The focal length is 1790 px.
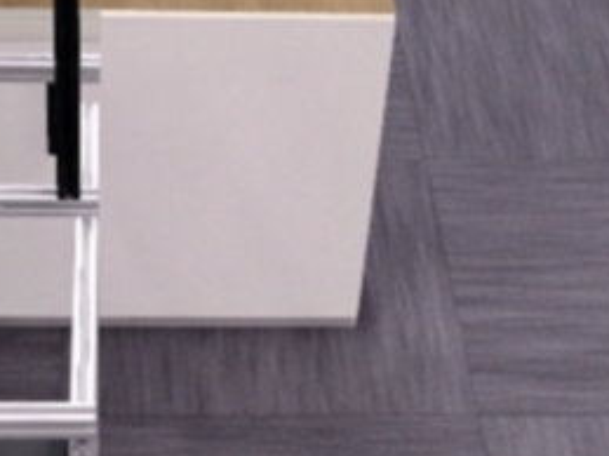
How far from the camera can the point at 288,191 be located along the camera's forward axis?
6.977ft

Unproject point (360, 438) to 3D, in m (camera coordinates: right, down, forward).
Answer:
(0.067, 0.252, 2.153)

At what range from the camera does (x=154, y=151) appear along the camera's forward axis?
207.1 centimetres

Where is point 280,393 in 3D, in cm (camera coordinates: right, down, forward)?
(-2.9, 20.3, 219.9)

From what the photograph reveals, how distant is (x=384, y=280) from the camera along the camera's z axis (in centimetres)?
237.0

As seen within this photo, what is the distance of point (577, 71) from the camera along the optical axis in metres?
2.77

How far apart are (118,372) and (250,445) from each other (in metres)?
0.20

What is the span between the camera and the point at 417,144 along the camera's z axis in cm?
259.9

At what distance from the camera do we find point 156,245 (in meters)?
2.17

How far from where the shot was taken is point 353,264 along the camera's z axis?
2.21 meters

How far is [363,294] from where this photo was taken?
7.698 ft

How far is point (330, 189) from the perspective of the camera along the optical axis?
2.13m

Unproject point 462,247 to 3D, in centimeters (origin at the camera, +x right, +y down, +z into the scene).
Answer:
(21.2, 2.7, 243.3)

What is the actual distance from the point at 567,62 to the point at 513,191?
13.49 inches
